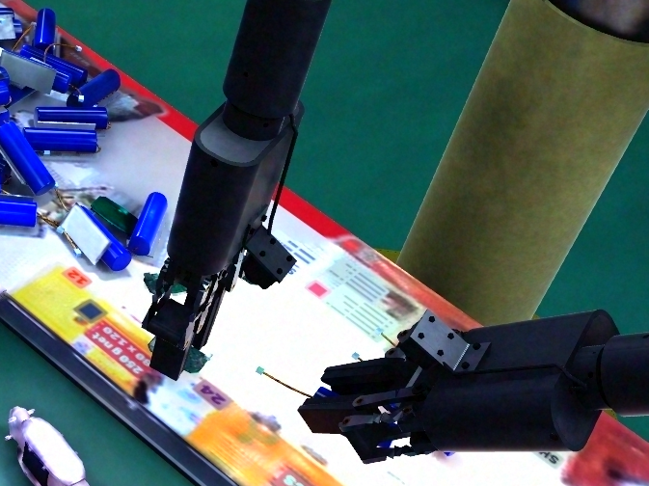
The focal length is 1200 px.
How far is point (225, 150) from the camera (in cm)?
71.2
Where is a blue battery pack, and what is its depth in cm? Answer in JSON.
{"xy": [76, 218], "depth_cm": 97.1}
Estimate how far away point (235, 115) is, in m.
0.721
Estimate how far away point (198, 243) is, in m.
0.748
